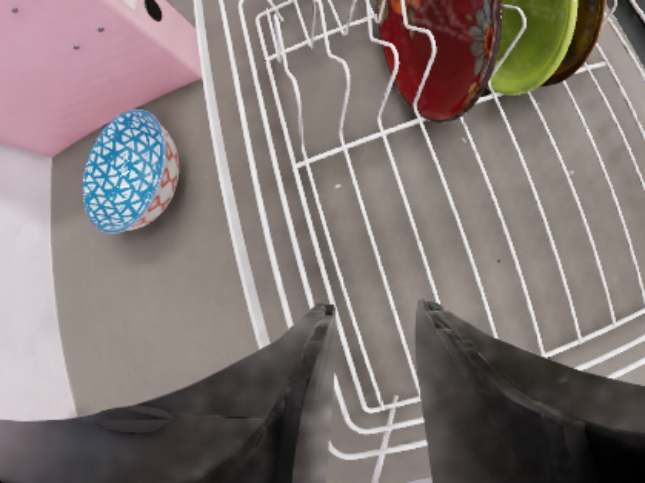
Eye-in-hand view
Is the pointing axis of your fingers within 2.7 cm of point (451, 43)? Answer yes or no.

no

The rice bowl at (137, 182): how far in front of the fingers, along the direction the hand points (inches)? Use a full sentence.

The along-axis distance from the fingertips to the rice bowl at (137, 182) works out to 8.7 in.

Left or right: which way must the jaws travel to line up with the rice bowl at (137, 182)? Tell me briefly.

The rice bowl at (137, 182) lies to the gripper's left.

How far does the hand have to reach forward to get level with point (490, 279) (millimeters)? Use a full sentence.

The forward offset of point (490, 279) from the gripper's fingertips along the approach axis is 106 mm.

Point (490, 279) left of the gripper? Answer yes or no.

no

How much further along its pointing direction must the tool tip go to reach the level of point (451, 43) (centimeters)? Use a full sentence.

The forward offset of point (451, 43) from the gripper's fingertips along the approach axis is 18.1 cm.

